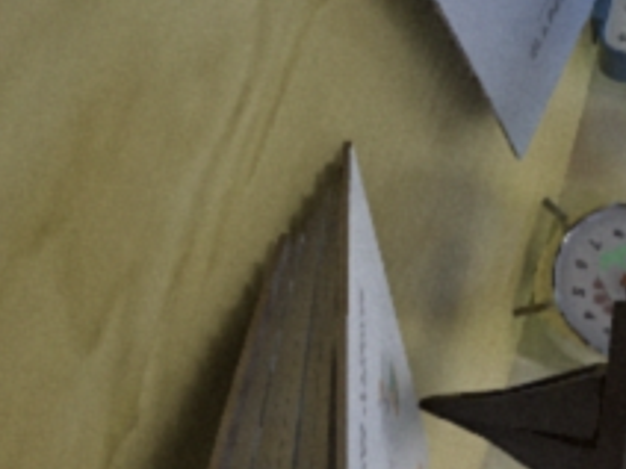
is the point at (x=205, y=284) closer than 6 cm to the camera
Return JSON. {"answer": false}
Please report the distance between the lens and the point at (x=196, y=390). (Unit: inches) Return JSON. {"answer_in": 5.1}
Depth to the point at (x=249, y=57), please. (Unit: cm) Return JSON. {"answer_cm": 12.3}
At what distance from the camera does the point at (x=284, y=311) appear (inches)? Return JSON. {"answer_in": 5.3}
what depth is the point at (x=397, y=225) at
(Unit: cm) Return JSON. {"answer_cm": 20.5}
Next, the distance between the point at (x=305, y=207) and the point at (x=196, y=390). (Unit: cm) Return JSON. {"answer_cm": 5.0}
